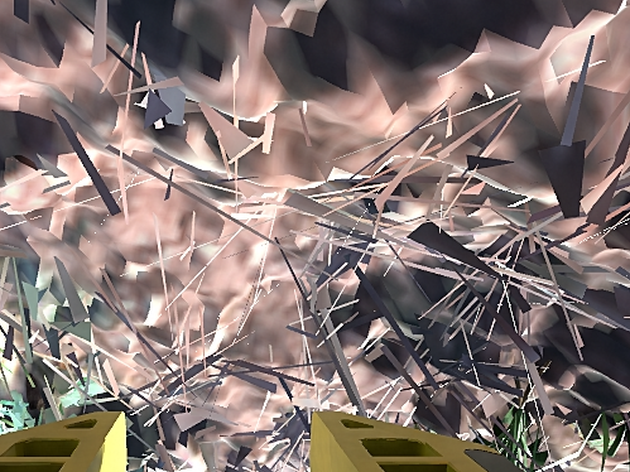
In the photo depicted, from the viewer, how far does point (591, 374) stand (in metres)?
0.24

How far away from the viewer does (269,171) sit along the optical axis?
0.16m

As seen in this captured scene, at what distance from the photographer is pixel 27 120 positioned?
178 millimetres

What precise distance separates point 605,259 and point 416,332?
0.203 feet

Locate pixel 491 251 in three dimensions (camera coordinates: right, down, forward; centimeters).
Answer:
(4.9, 0.4, 22.4)

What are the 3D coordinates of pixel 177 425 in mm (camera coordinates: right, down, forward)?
(-51, 70, 280)

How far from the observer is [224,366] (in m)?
0.26

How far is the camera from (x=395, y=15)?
12.8 cm

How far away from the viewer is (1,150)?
0.17 meters

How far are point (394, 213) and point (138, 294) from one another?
0.08m

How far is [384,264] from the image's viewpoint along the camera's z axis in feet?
0.78

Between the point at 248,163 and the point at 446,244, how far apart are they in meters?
0.06

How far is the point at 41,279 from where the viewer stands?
224 millimetres

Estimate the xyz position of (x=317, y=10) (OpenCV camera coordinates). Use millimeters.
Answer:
(0, -41, 136)

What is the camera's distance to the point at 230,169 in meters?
0.17
